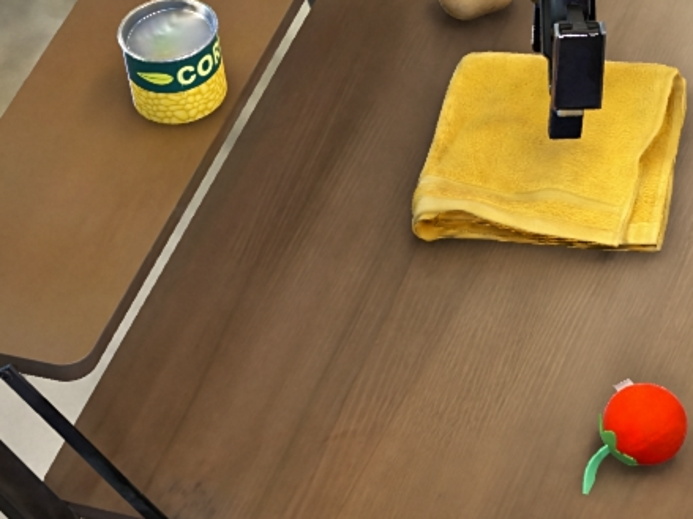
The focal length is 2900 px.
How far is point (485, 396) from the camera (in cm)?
187.6
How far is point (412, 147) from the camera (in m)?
2.056
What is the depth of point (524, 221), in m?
1.956
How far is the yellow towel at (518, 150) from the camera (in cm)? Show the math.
Real size ~ 16.9 cm
Edge pixels: (431, 144), (675, 161)
Size in the image = sqrt((675 - 431)**2 + (161 - 144)**2) = 245 px
Distance = focal length * real size / size in the image = 2900 * 16.9 / 245 = 200.0 cm
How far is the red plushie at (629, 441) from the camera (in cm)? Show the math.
Real size ~ 4.8 cm
Edge pixels: (600, 434), (675, 452)
Size in the image = sqrt((675 - 600)**2 + (452 - 434)**2) = 77 px
Distance = focal length * real size / size in the image = 2900 * 4.8 / 77 = 180.8 cm
